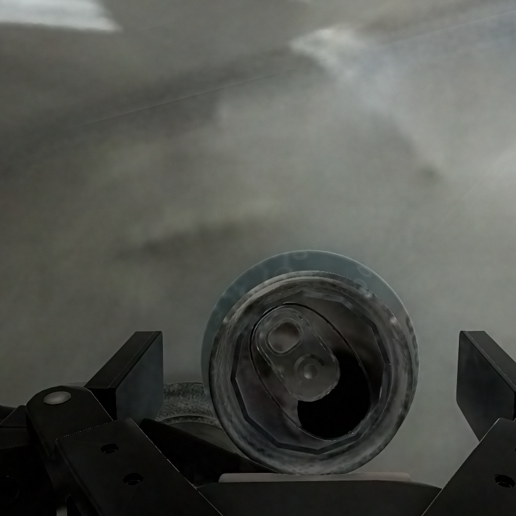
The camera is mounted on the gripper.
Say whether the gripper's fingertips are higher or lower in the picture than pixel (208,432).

The gripper's fingertips are higher in the picture.

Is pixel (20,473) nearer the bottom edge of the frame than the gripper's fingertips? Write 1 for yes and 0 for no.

1.

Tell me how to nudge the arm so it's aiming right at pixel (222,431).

Roughly 3.8 cm to the left and 8.1 cm down.

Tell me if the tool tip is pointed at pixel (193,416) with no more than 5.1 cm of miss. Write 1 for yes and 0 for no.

0

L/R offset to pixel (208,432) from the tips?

About 4.6 cm to the left, I think.

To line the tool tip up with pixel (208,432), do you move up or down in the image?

The answer is down.

